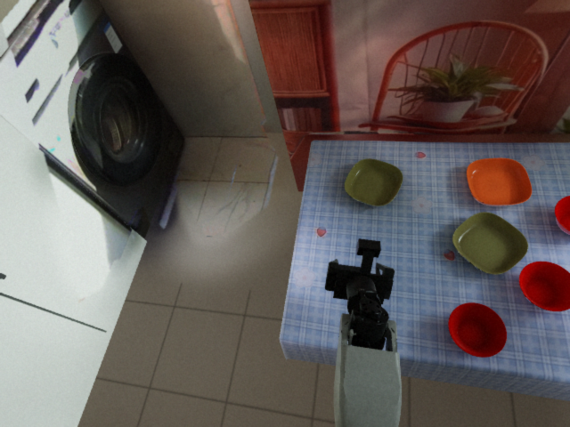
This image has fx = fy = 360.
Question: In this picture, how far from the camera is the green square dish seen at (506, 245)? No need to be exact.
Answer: About 87 cm

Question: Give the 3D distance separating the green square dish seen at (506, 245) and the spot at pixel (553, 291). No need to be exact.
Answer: About 13 cm

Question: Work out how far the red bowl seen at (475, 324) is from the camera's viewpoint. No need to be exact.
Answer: About 80 cm

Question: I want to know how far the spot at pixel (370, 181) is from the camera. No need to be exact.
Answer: About 103 cm

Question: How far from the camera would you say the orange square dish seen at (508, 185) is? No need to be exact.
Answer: About 95 cm

